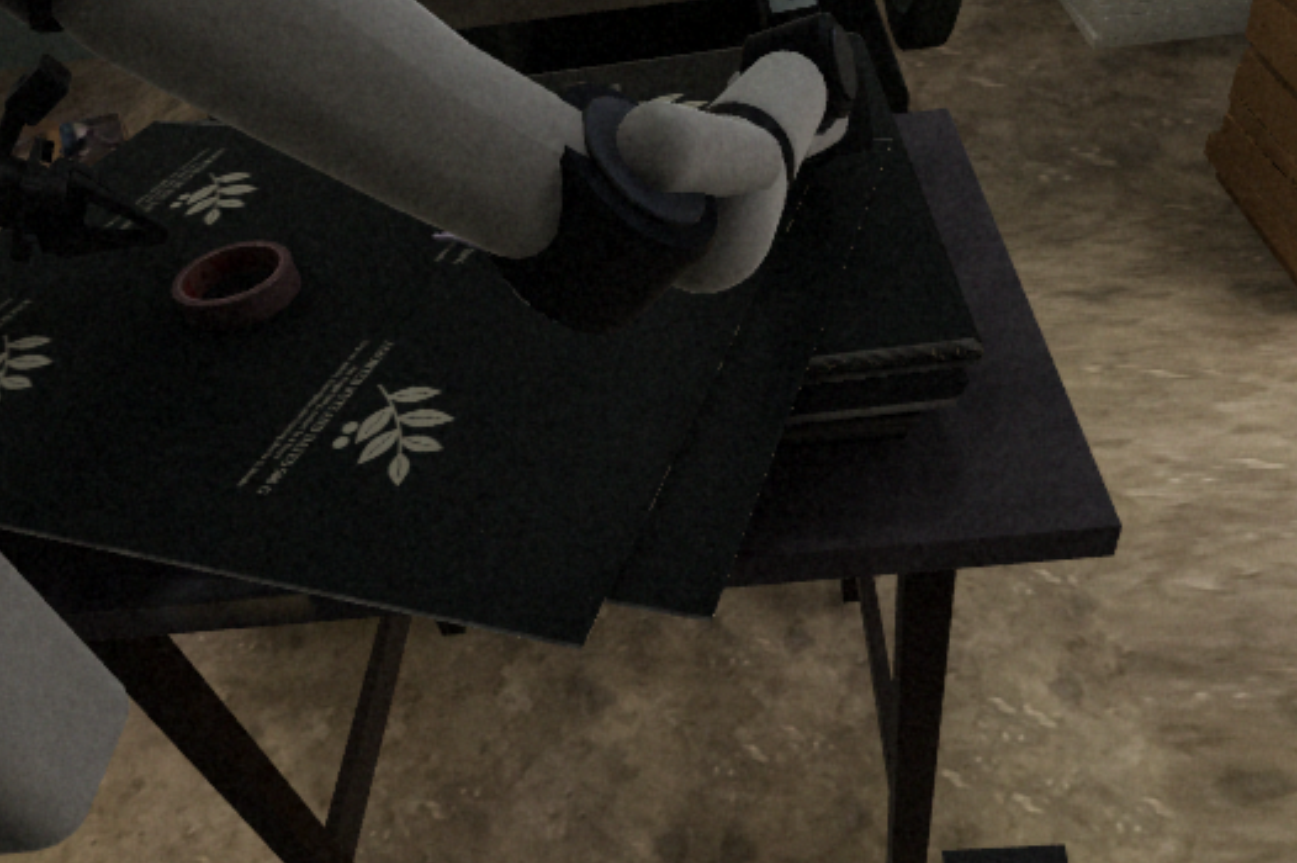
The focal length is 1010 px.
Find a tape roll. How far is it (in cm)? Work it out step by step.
Pixel: (210, 272)
Opposite edges: (182, 312), (290, 258)
Apparent span = √((290 − 182)² + (312 − 258)²) = 121 px
Physical span ≈ 9.3 cm
Depth = focal length × physical span ÷ apparent span = 1010 × 9.3 ÷ 121 = 77.6 cm
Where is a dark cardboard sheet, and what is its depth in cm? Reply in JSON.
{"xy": [765, 351], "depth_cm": 70.5}
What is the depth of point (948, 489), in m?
0.734
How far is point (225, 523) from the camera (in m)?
0.639
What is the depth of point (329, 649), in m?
1.721
